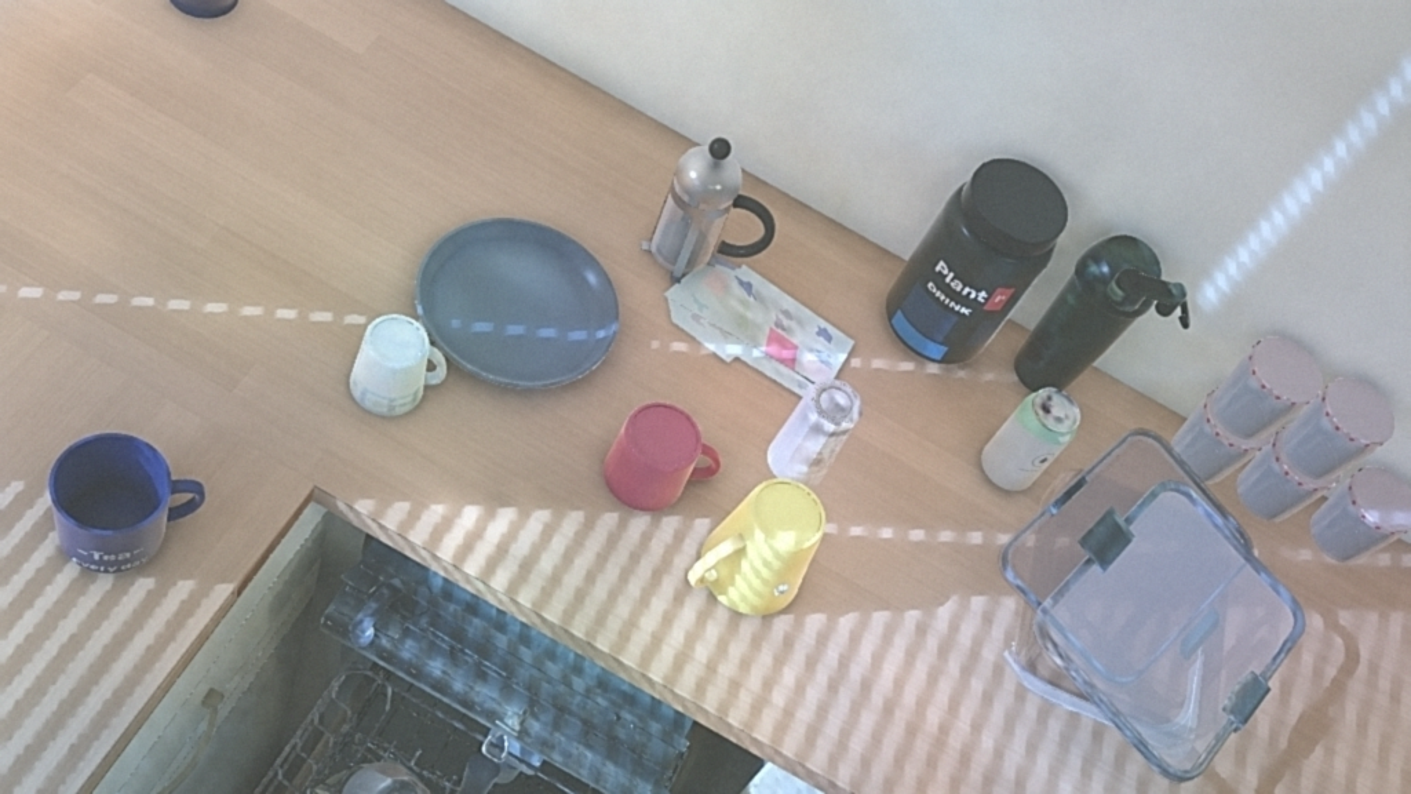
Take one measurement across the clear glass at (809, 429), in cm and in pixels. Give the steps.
Physical span ≈ 6.4 cm
Edges: (789, 416), (840, 448)
Apparent span = √((840 − 789)² + (448 − 416)²) = 60 px
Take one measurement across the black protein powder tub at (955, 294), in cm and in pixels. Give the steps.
Physical span ≈ 12.8 cm
Edges: (913, 249), (1009, 314)
Apparent span = √((1009 − 913)² + (314 − 249)²) = 116 px
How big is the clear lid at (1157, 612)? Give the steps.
Physical span ≈ 24.1 cm
Edges: (1083, 534), (1252, 714)
Apparent span = √((1252 − 1083)² + (714 − 534)²) = 247 px
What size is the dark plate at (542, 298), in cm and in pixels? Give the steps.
Physical span ≈ 21.6 cm
Edges: (416, 303), (618, 303)
Apparent span = 618 − 416 = 202 px
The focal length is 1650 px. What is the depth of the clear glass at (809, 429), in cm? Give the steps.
Depth = focal length × physical span ÷ apparent span = 1650 × 6.4 ÷ 60 = 176.0 cm
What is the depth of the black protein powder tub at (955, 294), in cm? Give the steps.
Depth = focal length × physical span ÷ apparent span = 1650 × 12.8 ÷ 116 = 182.1 cm
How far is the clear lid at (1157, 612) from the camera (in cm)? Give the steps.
Depth = focal length × physical span ÷ apparent span = 1650 × 24.1 ÷ 247 = 161.0 cm
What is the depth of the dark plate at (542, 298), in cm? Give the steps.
Depth = focal length × physical span ÷ apparent span = 1650 × 21.6 ÷ 202 = 176.4 cm
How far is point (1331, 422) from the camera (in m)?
1.75
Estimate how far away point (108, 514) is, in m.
1.49
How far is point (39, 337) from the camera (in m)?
1.58
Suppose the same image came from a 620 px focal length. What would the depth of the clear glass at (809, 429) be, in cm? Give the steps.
Depth = focal length × physical span ÷ apparent span = 620 × 6.4 ÷ 60 = 66.1 cm
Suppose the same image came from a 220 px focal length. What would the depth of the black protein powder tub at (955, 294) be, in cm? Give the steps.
Depth = focal length × physical span ÷ apparent span = 220 × 12.8 ÷ 116 = 24.3 cm
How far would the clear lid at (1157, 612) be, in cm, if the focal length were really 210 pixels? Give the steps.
Depth = focal length × physical span ÷ apparent span = 210 × 24.1 ÷ 247 = 20.5 cm
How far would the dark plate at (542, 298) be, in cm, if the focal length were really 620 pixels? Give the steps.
Depth = focal length × physical span ÷ apparent span = 620 × 21.6 ÷ 202 = 66.3 cm
